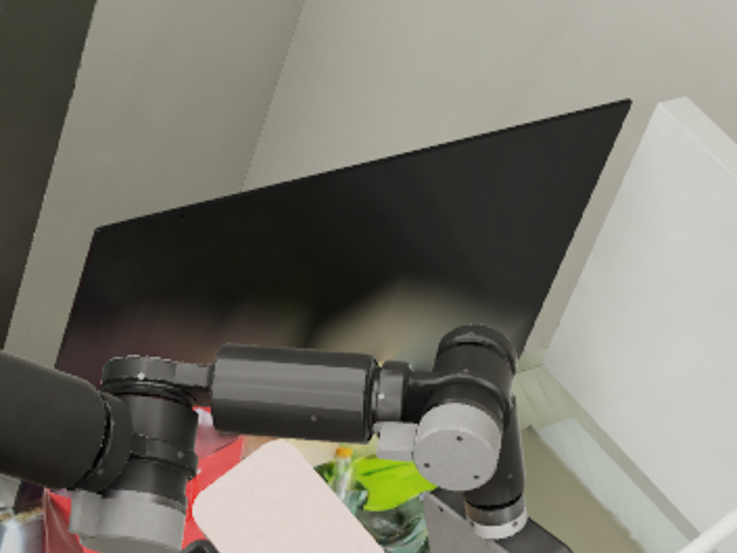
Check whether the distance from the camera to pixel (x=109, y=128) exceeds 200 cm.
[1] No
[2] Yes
2
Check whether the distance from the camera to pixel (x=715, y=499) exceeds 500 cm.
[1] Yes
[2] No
2
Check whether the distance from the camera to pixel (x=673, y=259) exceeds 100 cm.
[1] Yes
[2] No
1
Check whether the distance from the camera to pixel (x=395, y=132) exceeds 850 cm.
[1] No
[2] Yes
1
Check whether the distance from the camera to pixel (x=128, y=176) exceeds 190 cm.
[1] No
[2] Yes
2
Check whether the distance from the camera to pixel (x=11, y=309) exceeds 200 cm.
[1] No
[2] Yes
2
